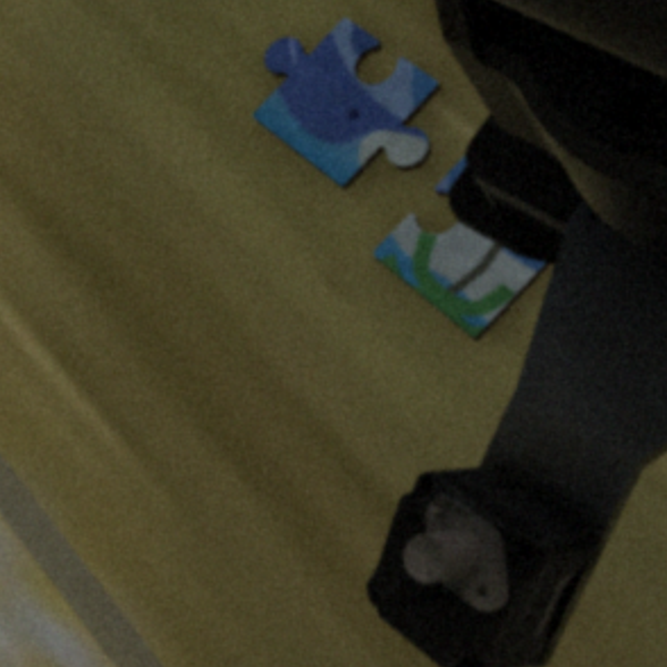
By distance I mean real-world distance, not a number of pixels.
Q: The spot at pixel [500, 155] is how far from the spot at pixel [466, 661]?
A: around 9.3 cm
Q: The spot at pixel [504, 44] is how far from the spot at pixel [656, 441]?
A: around 6.8 cm
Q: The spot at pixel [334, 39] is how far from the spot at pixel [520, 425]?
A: around 23.6 cm
